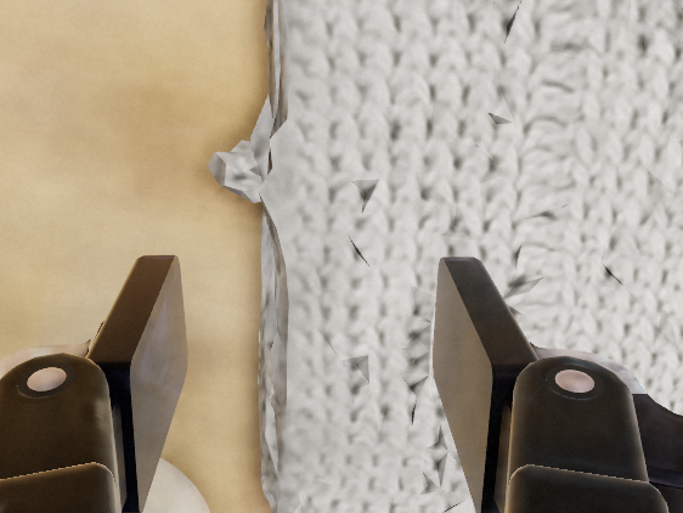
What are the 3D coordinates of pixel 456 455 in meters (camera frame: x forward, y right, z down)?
(0.181, 0.026, 0.045)

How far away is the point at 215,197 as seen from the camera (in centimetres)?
16.2

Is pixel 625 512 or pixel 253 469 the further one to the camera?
pixel 253 469

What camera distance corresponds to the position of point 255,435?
7.31 inches

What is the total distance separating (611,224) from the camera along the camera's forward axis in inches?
6.38

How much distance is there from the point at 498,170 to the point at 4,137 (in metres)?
0.098

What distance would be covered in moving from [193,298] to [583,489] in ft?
0.392

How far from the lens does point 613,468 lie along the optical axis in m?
0.072

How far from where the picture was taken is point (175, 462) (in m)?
0.188

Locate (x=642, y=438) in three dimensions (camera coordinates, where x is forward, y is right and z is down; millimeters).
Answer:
(87, 32, 19)

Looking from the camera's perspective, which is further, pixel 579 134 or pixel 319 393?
pixel 319 393

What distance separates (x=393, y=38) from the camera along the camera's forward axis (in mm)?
145

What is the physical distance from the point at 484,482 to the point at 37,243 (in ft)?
0.353

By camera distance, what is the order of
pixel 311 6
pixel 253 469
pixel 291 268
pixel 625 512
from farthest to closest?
pixel 253 469 → pixel 291 268 → pixel 311 6 → pixel 625 512

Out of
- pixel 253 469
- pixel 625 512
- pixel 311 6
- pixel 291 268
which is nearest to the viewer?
pixel 625 512

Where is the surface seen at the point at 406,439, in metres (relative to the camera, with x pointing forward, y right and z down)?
(0.179, 0.014, 0.041)

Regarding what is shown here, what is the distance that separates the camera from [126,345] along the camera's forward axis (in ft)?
0.315

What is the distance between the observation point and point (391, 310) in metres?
0.167

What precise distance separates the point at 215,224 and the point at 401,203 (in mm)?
39

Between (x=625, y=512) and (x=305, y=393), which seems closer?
(x=625, y=512)

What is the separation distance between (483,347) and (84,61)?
0.317 ft

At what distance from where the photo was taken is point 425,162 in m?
0.155

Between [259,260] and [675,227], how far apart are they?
0.085 metres
